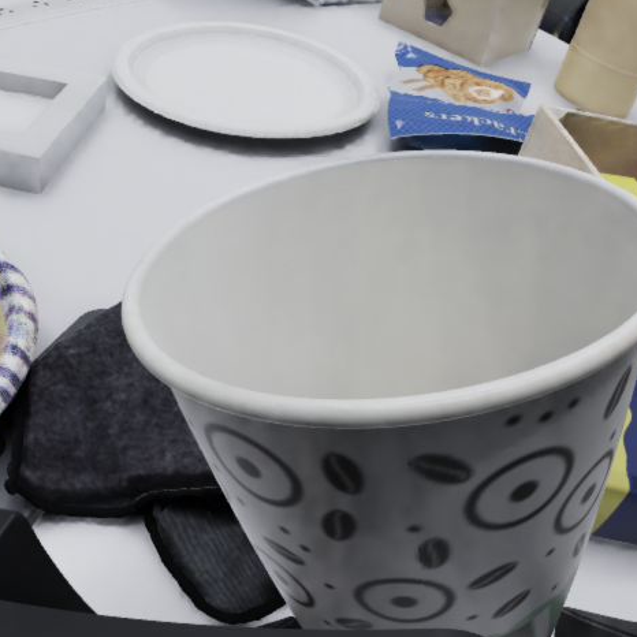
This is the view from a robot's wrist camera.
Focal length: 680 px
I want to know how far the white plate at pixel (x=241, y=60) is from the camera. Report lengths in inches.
approximately 21.9 inches
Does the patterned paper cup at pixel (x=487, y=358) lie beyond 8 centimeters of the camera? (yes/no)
yes
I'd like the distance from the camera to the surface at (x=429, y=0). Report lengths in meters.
approximately 0.767 meters
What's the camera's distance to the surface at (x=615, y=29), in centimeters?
approximately 58.3 centimeters
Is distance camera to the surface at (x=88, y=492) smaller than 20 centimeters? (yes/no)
no
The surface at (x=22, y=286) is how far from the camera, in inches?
approximately 10.8 inches
